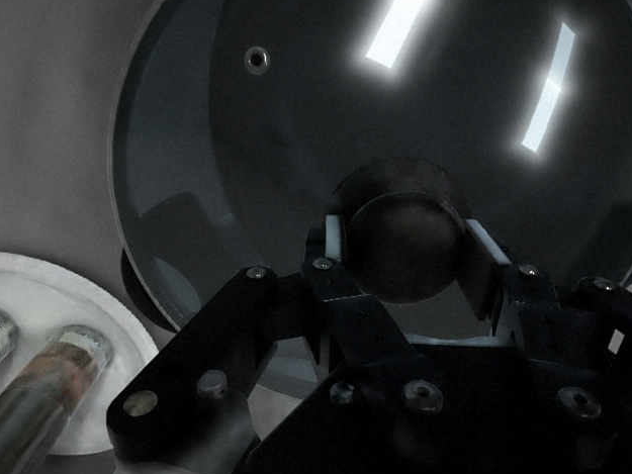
(1) Along the optical axis, what's the offset from pixel (182, 359) to pixel (432, 256)? Use a full sentence.
Solution: Measured from the camera, pixel (432, 256) sits behind pixel (182, 359) by 0.060 meters.
(2) Which of the two, pixel (309, 335) or pixel (404, 416), is further from the camera? Use a full sentence.
Solution: For pixel (309, 335) versus pixel (404, 416), the deeper object is pixel (309, 335).
(3) Quick one: depth of pixel (461, 231)? Use a full sentence.
Solution: The picture puts pixel (461, 231) at a depth of 0.149 meters.
(4) Tell me the distance from the viewpoint to pixel (333, 471). Use a full sentence.
Solution: The camera's distance to pixel (333, 471) comes out to 0.068 meters.
(5) I'd like the distance from the camera to pixel (516, 317). Use a full sentence.
Solution: Relative to the camera, pixel (516, 317) sits at a depth of 0.099 meters.
